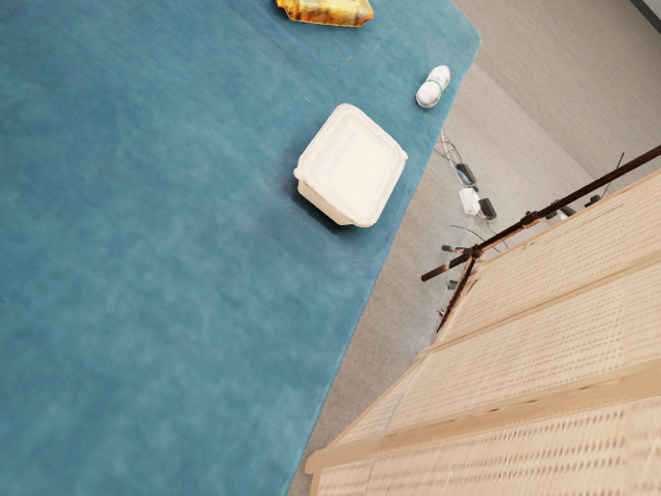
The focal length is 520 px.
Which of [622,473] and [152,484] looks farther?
[622,473]

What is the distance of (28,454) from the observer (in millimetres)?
417

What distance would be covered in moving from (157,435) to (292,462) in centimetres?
14.1

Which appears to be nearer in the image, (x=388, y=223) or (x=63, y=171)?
(x=63, y=171)

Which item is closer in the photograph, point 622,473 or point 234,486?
point 234,486

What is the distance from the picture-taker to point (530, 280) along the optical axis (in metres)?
1.518

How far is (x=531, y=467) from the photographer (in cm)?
77.8

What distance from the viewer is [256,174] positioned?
2.199ft

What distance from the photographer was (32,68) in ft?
1.842

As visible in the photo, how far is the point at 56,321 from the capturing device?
0.469 m

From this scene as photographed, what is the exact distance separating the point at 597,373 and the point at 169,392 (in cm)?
62.5

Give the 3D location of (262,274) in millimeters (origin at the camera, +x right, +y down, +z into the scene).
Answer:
(-79, 31, 611)

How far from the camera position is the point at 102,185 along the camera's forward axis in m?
0.549

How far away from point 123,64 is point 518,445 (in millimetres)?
779

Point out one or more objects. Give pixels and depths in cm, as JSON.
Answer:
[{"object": "black power adapter", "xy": [481, 205], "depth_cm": 215.6}]

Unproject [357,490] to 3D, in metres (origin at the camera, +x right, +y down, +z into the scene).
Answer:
(0.058, 0.511, 1.106)

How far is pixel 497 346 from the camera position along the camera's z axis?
124.2 cm

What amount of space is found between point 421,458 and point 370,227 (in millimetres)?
503
